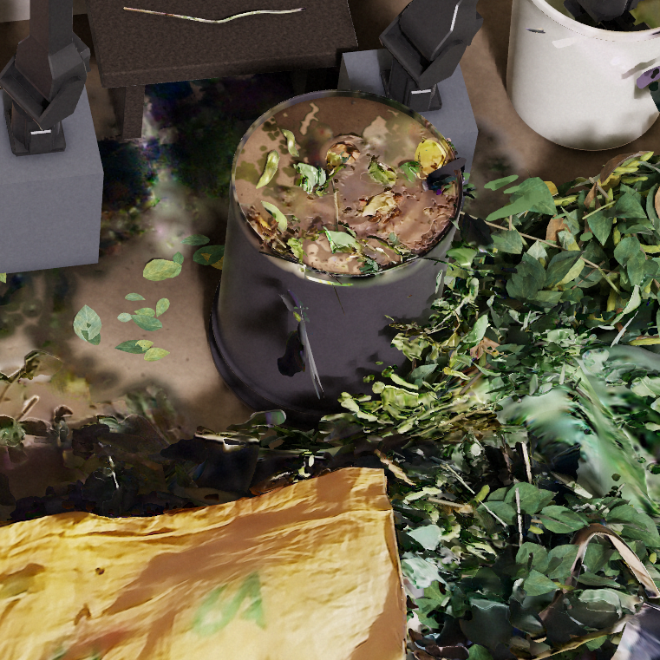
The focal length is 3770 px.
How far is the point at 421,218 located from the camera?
4339 millimetres

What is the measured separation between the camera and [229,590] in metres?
4.036

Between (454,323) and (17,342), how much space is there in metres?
0.566

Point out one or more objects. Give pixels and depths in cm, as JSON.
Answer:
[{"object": "leafy plants", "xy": [512, 324], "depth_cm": 440.7}]

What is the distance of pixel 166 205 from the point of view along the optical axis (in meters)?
4.710

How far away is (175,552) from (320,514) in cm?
17.4

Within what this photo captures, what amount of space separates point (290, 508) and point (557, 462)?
0.374m

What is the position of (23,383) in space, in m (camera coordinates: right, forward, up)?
(-0.368, 4.543, -0.065)

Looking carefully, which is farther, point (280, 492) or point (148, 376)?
point (148, 376)

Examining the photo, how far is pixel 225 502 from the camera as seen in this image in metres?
4.304

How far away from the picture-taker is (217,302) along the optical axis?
4578mm

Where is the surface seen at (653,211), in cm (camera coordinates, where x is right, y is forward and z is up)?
(38.6, 450.2, 14.2)

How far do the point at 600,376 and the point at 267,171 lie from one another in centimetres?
46.2

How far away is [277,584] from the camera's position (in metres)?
4.023

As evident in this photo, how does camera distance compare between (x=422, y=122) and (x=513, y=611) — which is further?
(x=422, y=122)

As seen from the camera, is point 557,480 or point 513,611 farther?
point 557,480

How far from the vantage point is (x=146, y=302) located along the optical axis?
4625 millimetres

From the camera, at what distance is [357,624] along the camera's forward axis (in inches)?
155.76
